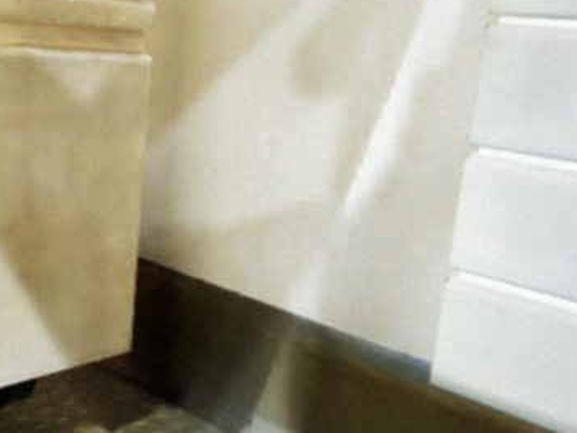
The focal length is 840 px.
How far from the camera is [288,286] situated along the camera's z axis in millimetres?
743

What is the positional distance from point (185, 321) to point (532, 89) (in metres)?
0.460

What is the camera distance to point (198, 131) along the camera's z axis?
2.612ft

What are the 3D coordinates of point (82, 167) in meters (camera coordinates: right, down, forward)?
(-0.159, -0.038, 0.641)

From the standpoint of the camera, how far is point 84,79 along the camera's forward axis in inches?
24.60

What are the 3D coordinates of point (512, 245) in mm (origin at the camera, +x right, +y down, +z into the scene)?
(124, 16, 475)

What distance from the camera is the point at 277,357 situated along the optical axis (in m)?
0.748

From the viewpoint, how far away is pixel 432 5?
2.073ft

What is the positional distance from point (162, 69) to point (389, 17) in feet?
0.854

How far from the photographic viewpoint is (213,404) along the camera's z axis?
0.804 metres

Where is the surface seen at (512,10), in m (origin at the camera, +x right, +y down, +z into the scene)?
(0.121, -0.111, 0.463)

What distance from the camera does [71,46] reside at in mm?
621

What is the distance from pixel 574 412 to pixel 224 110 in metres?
0.429

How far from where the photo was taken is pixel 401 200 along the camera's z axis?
0.663 m

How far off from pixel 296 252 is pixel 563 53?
0.337m

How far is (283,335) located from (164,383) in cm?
17.3

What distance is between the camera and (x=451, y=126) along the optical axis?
0.631 meters

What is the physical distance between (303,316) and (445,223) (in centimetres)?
15.9
